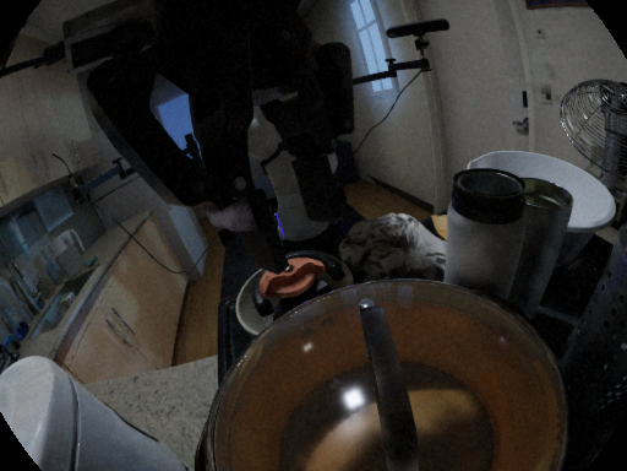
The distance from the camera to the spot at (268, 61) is 8.7cm.
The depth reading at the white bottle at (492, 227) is 14.2cm.
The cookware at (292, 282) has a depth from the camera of 21.4cm.
